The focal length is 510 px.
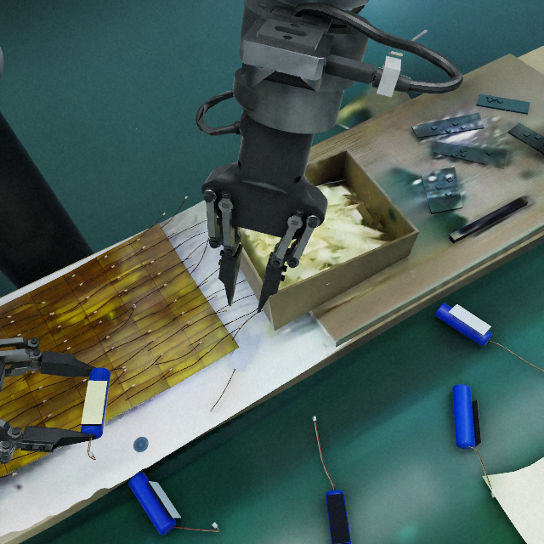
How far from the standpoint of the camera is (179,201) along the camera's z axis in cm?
176.8

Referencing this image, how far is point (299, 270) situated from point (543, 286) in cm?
31.8

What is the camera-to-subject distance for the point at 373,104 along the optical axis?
1937 mm

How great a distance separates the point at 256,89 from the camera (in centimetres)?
30.5

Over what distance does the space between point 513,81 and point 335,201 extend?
0.395 metres

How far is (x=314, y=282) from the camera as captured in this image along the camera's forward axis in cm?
58.7

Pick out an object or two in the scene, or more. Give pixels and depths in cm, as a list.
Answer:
- circuit board [471, 123]: 77.4 cm
- rectangular bar [469, 229]: 66.1 cm
- brown cardboard box [304, 292]: 59.2 cm

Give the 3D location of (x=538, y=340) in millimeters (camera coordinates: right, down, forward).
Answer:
(322, 83, 616)

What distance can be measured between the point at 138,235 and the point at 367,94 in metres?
1.505

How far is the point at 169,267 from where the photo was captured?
2.266 ft

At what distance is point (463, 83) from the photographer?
829 millimetres

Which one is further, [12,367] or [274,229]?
[12,367]

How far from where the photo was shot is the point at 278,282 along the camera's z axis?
0.416 metres

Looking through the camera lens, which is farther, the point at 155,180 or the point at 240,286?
the point at 155,180

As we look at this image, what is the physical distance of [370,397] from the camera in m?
0.596

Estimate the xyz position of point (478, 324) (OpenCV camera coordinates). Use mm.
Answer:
(247, 62, 610)

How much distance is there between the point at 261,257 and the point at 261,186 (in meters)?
0.272

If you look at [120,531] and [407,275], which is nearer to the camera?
[120,531]
